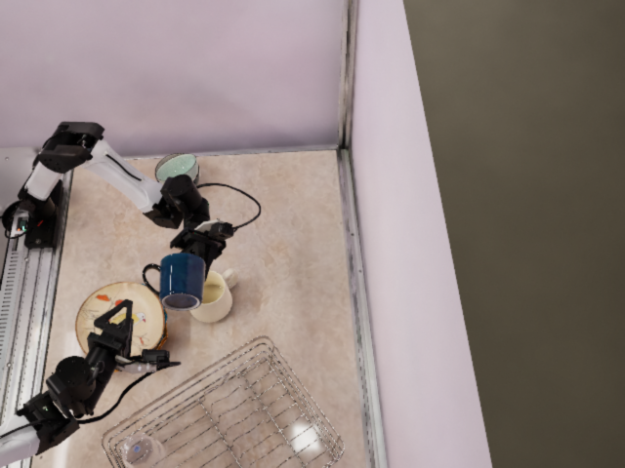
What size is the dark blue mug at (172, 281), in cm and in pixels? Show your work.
Actual span ≈ 11.7 cm
Edges: (143, 281), (204, 281)
Span in the image = 204 - 143 = 61 px
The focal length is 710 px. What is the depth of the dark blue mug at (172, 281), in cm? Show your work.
Distance = focal length * actual span / span in the image = 710 * 11.7 / 61 = 136.2 cm
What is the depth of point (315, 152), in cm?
193.1
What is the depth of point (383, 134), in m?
1.290
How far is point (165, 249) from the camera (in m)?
1.776
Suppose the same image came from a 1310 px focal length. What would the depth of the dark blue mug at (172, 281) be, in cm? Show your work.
Distance = focal length * actual span / span in the image = 1310 * 11.7 / 61 = 251.3 cm
